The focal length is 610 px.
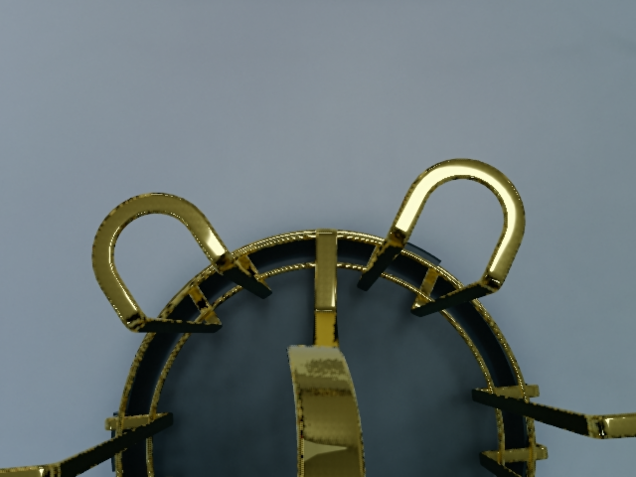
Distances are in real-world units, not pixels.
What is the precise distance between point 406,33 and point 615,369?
223 mm

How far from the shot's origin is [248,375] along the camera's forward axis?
31.1cm

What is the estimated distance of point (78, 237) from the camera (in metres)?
0.339

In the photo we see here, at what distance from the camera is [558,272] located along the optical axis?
34.4cm

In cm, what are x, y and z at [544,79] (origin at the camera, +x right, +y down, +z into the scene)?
(13.1, -9.2, 35.5)

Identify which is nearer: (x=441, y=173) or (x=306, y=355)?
(x=306, y=355)

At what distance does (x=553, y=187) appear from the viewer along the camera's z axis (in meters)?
0.349

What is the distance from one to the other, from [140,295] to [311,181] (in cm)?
11.3

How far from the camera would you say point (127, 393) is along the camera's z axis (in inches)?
10.89

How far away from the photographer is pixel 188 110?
1.140 feet

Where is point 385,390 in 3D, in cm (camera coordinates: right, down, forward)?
(3.4, 7.7, 31.0)

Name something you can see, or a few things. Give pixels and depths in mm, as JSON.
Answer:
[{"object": "cup rack", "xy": [349, 385], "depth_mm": 102}]

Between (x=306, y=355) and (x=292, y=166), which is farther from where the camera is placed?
(x=292, y=166)

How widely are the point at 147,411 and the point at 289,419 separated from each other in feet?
0.234

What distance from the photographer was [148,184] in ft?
1.124

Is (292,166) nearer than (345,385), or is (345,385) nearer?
(345,385)

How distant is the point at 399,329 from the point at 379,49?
16.1 centimetres

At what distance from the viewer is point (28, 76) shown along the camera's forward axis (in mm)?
347
